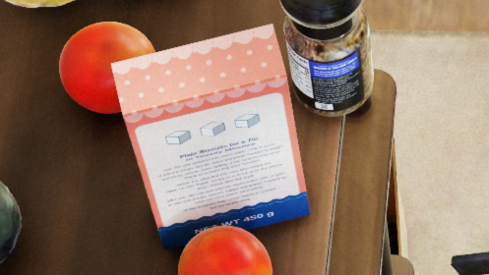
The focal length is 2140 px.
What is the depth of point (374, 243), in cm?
171.9
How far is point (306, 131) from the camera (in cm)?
137.2
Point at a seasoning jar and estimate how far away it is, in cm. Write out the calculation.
Pixel: (336, 78)
Edge pixels: (289, 61), (371, 52)
Apparent size = √((371 - 289)² + (61 - 52)²) = 82 px
Real size ≈ 5.2 cm
Depth = focal length · real size / apparent size = 2140 · 5.2 / 82 = 135.7 cm
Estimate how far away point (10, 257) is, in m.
1.354
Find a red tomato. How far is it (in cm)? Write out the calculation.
Pixel: (238, 269)
Edge pixels: (178, 273), (272, 273)
Apparent size = 272 - 178 = 94 px
Real size ≈ 5.7 cm
Depth = focal length · real size / apparent size = 2140 · 5.7 / 94 = 129.8 cm
